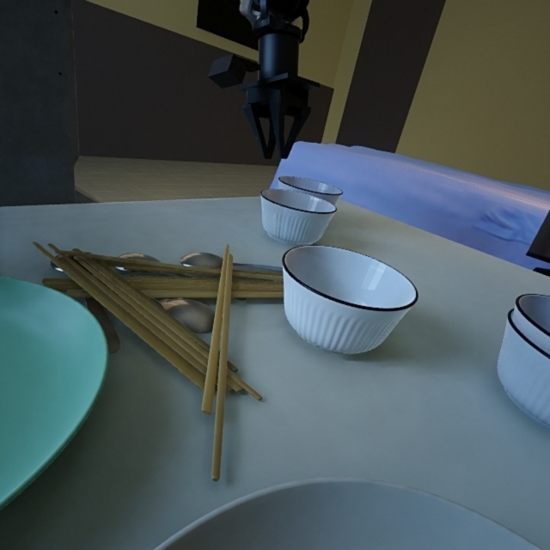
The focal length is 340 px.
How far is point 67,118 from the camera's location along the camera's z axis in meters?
0.539

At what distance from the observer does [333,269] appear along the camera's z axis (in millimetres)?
334

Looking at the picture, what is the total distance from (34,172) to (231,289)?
1.446 ft

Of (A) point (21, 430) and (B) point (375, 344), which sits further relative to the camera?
(B) point (375, 344)

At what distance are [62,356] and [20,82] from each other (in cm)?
48.6

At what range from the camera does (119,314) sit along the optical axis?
0.250 metres

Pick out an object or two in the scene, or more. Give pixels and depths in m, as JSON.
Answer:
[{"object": "white bowl", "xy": [289, 213], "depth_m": 0.447}, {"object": "wooden chopstick", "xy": [112, 272], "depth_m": 0.291}]

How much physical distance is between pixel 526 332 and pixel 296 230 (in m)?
0.285

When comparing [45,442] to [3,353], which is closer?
[45,442]

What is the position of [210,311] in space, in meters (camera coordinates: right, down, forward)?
(-0.053, 0.030, 0.280)

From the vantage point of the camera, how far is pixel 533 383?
23.7 cm

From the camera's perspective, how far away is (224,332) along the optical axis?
252 mm

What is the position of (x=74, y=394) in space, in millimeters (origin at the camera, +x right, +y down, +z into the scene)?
(-103, 61, 175)

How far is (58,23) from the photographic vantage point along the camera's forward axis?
1.586 feet

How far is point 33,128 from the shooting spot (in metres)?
0.513

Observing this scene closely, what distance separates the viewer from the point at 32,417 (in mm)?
168

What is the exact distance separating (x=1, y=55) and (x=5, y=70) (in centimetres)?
1.7

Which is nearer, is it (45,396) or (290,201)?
(45,396)
